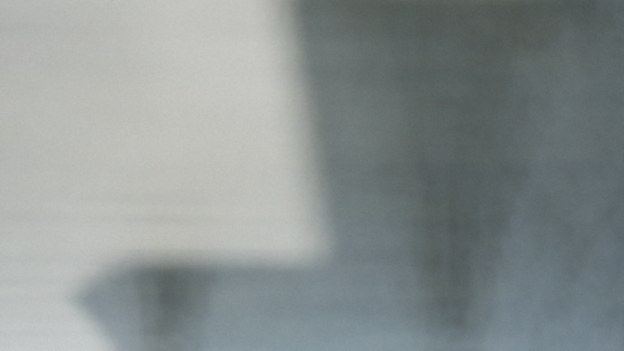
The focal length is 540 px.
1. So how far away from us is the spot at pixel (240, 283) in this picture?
67 mm
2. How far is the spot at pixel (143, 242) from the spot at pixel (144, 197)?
8 mm
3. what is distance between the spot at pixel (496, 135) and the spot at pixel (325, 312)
35 mm
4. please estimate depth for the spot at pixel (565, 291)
69 mm
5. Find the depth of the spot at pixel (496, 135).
50 mm
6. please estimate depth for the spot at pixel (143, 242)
61 mm
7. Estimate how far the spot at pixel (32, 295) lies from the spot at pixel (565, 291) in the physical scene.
68 mm
